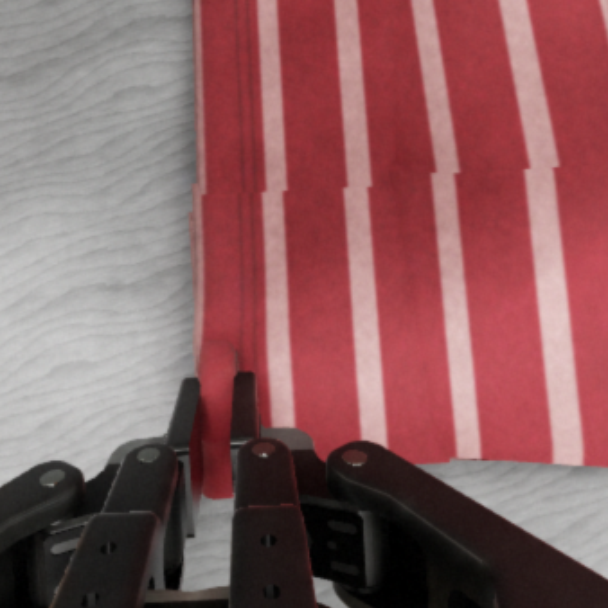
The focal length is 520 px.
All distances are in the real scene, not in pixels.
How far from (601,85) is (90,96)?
0.157m

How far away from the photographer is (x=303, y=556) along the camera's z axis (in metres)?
0.091

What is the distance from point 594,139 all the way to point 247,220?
4.04 inches

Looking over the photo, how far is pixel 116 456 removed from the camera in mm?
130

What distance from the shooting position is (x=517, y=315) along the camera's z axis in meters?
0.165

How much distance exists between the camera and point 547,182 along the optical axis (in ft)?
0.506

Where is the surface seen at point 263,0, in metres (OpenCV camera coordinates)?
(-0.013, -0.100, 0.151)

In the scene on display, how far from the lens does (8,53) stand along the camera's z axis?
0.495ft

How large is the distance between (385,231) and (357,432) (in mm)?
61

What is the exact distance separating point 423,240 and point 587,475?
0.296 feet

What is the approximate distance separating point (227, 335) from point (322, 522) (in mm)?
64

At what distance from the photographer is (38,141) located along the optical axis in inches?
6.21

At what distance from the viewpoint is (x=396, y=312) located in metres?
0.170

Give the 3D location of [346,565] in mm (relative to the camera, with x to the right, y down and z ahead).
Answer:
(6, 45, 118)

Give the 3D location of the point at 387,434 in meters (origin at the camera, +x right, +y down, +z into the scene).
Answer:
(0.023, 0.034, 0.177)

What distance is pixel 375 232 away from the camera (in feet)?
0.541

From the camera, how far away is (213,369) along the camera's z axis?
157 millimetres
